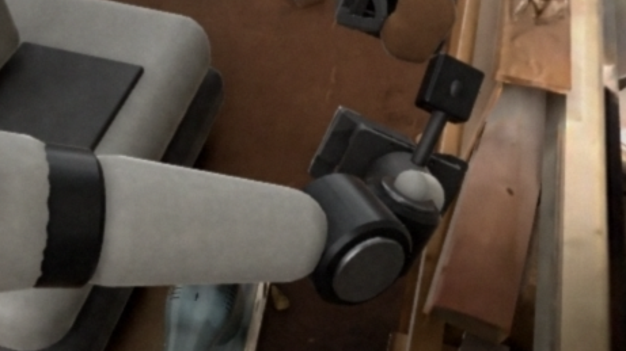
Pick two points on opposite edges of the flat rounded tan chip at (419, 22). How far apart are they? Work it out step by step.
Physical size ≈ 5.5 cm
Opposite edges: (395, 9), (446, 36)
Size in the image = √((446 − 395)² + (36 − 9)²) = 58 px
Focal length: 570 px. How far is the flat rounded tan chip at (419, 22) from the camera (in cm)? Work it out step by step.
Distance = focal length × physical size ÷ size in the image = 570 × 5.5 ÷ 58 = 54.1 cm
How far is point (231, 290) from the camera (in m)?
0.581
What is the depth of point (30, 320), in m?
0.498
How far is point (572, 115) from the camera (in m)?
0.629
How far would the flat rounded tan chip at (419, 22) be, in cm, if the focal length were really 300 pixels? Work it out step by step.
Distance = focal length × physical size ÷ size in the image = 300 × 5.5 ÷ 58 = 28.4 cm
